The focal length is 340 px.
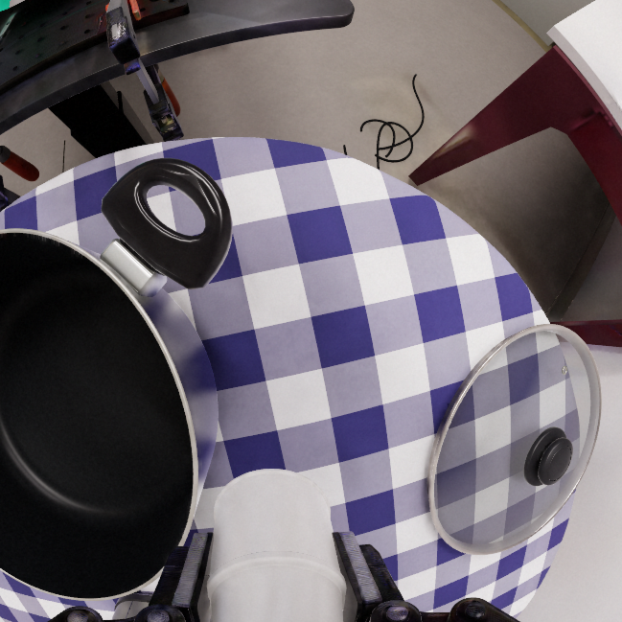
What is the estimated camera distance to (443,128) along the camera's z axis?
1153mm

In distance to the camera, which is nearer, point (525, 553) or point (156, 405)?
point (156, 405)

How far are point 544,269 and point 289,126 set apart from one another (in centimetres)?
116.9

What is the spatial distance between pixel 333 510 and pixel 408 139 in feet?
4.030

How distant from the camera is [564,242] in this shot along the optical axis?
123.3cm

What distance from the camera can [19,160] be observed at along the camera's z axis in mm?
276

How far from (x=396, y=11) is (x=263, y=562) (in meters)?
1.905

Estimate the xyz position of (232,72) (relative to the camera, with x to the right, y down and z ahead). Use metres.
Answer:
(-0.266, -0.908, 1.042)

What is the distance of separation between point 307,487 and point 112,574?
17.6 centimetres

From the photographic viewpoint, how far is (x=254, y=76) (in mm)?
1053

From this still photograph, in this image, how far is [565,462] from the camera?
9.17 inches

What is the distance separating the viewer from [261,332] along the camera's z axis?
251 millimetres

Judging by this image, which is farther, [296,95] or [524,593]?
[296,95]

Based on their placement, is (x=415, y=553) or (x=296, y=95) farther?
(x=296, y=95)

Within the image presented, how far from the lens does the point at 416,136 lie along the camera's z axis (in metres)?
1.134

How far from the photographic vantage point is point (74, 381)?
225 mm

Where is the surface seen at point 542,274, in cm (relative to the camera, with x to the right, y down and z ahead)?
(98.6, -15.0, 120.6)

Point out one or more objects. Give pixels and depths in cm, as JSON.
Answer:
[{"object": "glass pot lid", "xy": [486, 458], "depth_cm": 24.9}, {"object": "white container", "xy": [300, 612], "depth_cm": 5.4}, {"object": "black pot", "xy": [55, 470], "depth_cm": 21.8}]
